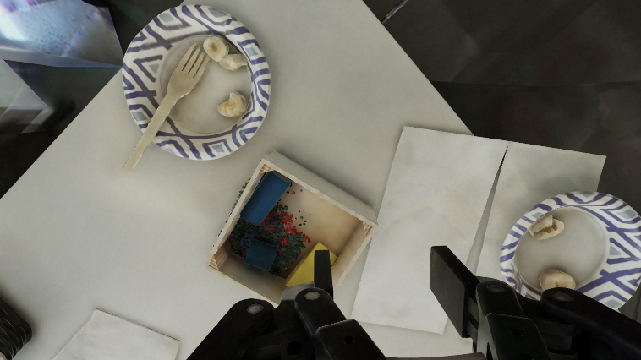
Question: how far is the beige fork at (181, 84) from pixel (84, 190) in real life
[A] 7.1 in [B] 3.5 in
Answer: A

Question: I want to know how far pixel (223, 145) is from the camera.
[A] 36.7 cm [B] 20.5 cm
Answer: A

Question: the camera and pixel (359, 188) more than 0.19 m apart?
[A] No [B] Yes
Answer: B

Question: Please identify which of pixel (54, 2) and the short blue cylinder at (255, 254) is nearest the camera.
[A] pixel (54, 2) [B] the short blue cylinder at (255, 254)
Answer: B

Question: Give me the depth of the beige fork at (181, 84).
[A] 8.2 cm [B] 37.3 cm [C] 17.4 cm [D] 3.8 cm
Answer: B

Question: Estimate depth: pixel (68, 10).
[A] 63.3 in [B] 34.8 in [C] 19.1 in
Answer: B

